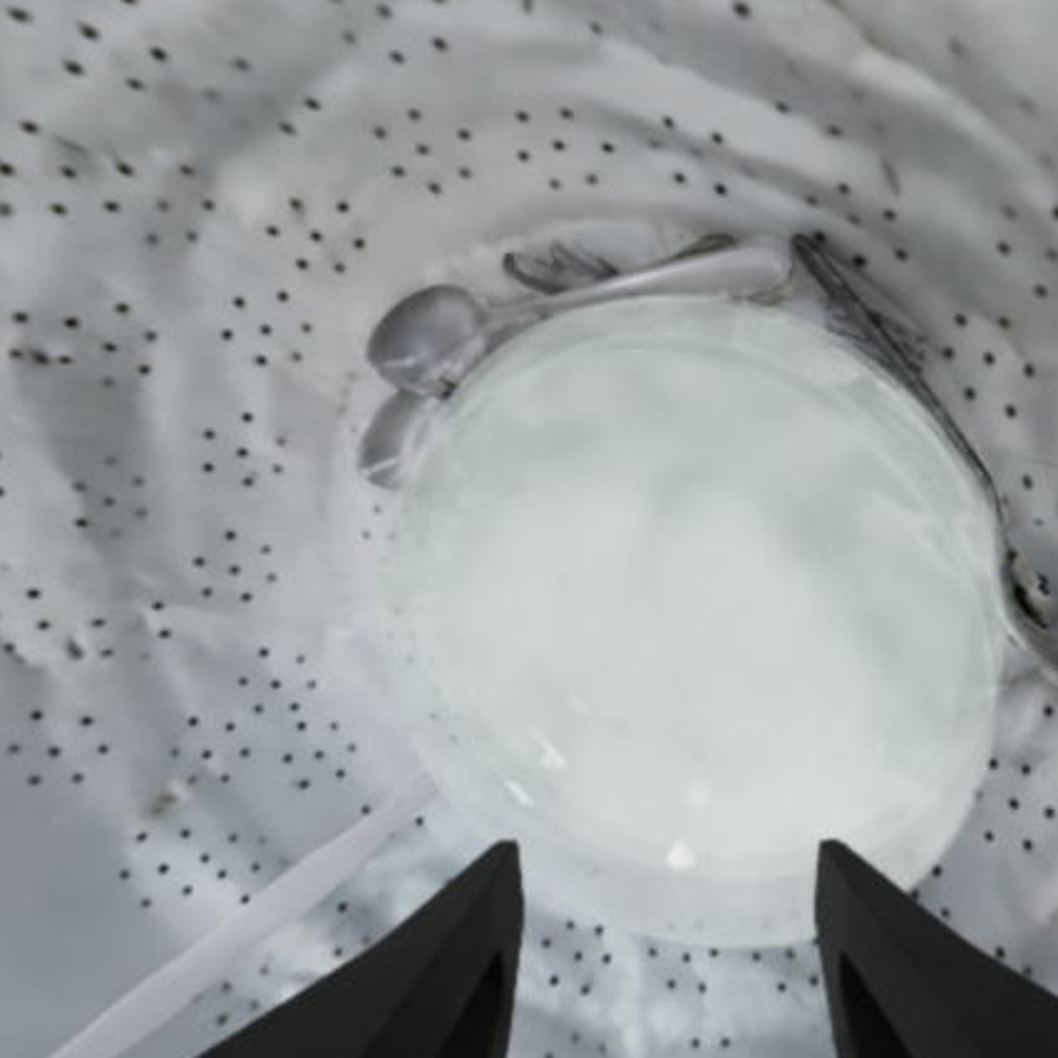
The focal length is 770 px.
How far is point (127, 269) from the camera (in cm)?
27.0
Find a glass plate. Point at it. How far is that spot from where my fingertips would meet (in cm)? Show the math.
Where the fingertips would meet: pixel (668, 875), depth ≈ 11.2 cm
Glass plate: pixel (644, 624), depth ≈ 29.2 cm
Forward = object depth - fingertip depth = 29.2 - 11.2 = 18.0 cm
Right of the fingertips ≈ -0.1 cm
Down from the fingertips ≈ -2.9 cm
Distance = √(forward² + right² + down²) = √(18.0² + (-0.1)² + (-2.9)²) = 18.2 cm
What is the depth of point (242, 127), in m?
0.240
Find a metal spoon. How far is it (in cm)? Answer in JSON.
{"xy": [1034, 632], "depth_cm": 22.2}
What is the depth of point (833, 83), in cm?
17.8
